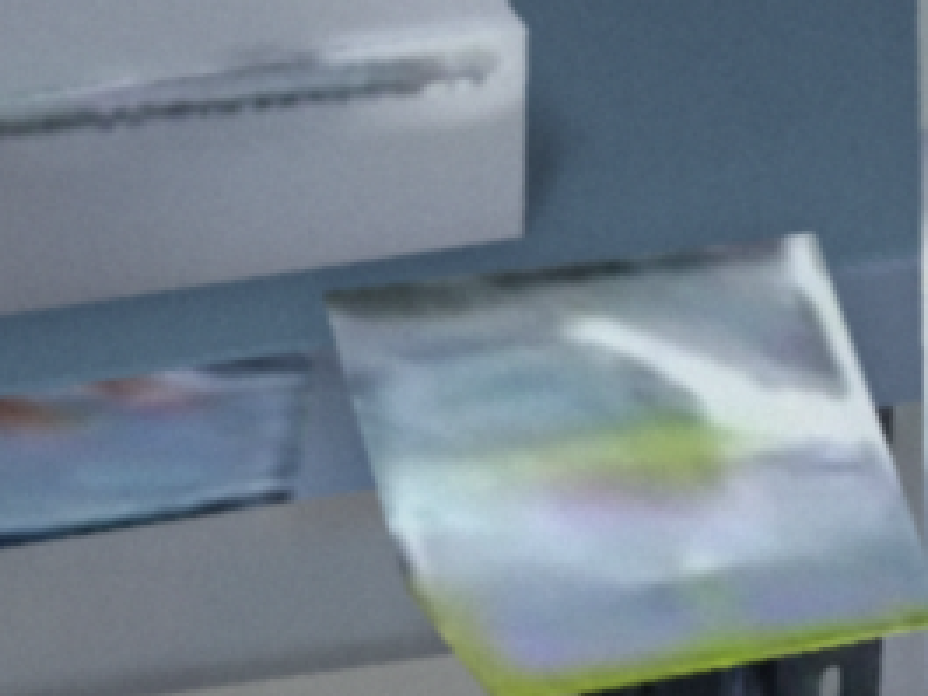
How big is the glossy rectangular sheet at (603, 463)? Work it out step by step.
Physical size ~ 10.4 cm
Opposite edges: (381, 506), (875, 411)
Apparent size = sqrt((875 - 381)**2 + (506 - 411)**2) = 503 px
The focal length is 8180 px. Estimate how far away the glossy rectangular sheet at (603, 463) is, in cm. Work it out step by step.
Distance = focal length * physical size / apparent size = 8180 * 10.4 / 503 = 169.1 cm
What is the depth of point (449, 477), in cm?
161.7
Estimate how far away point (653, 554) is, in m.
1.64
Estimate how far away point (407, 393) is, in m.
1.61
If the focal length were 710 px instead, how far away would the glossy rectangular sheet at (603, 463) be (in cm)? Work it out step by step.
Distance = focal length * physical size / apparent size = 710 * 10.4 / 503 = 14.7 cm
